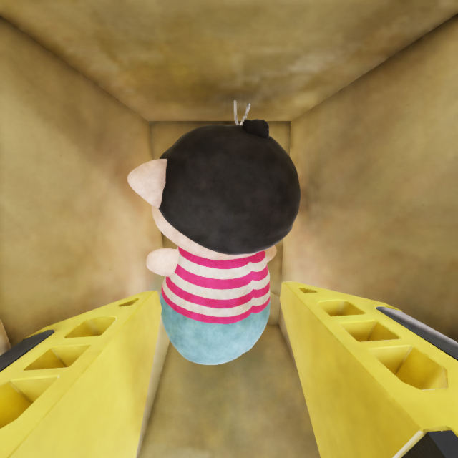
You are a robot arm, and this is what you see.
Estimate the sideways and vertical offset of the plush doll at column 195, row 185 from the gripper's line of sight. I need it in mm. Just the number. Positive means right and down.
-11, -43
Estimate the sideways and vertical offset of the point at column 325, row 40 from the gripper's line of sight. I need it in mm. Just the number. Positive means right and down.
+37, -95
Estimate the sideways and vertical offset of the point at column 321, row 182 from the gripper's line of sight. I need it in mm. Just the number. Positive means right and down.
+68, -36
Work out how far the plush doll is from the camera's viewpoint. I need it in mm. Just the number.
98
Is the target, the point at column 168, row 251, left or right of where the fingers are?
left
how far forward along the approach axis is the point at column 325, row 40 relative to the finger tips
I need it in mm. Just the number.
20
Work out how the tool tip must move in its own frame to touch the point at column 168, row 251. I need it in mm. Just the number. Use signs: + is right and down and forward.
-38, +12, +56
